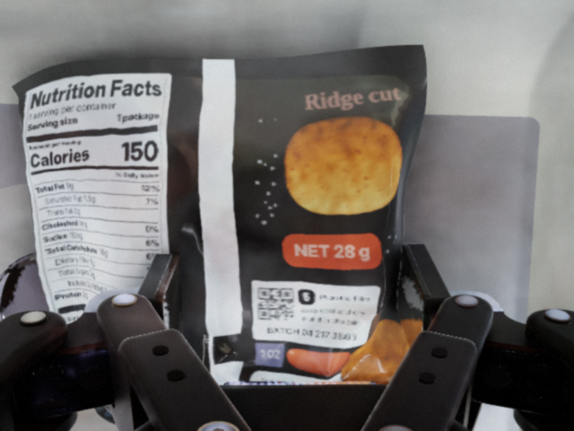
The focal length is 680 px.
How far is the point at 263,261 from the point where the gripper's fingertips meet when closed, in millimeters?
19

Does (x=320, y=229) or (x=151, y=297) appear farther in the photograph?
(x=320, y=229)

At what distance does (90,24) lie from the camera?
0.204 metres

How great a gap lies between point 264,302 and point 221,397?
0.080 m

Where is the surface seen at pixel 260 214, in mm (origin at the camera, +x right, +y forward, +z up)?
(-7, 181, 0)

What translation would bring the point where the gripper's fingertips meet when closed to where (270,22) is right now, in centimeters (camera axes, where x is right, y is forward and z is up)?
(-0.7, 0.1, 7.2)

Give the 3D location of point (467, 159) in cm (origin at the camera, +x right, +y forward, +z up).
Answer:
(5.8, 21.6, 1.8)

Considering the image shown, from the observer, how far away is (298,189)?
0.181 metres

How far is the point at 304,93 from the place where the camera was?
0.180 metres

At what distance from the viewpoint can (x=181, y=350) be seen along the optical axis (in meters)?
0.124

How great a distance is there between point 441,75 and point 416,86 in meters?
0.039

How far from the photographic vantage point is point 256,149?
18.1 cm

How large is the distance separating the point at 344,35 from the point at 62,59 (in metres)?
0.088

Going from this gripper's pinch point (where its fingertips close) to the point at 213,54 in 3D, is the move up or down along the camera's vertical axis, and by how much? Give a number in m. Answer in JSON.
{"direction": "up", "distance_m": 0.065}

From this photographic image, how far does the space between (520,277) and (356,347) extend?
0.069 m

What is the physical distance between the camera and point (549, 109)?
0.701 feet

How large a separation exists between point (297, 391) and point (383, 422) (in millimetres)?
22

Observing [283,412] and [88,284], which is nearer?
[283,412]

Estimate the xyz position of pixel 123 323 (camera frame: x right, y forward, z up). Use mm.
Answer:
(-34, 141, -22)

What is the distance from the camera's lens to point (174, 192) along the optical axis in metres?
0.183

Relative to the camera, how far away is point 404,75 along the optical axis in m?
0.175

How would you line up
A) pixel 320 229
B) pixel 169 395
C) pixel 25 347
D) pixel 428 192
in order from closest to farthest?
pixel 169 395 < pixel 25 347 < pixel 320 229 < pixel 428 192

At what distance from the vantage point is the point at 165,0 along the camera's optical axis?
19.7cm

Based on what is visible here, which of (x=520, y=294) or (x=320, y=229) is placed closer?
(x=320, y=229)

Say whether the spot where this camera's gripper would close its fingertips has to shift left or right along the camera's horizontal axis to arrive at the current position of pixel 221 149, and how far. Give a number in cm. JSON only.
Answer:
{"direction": "left", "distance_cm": 1.9}

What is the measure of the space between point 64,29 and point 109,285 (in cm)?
8.0

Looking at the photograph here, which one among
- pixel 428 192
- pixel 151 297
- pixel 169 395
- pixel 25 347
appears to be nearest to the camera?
pixel 169 395
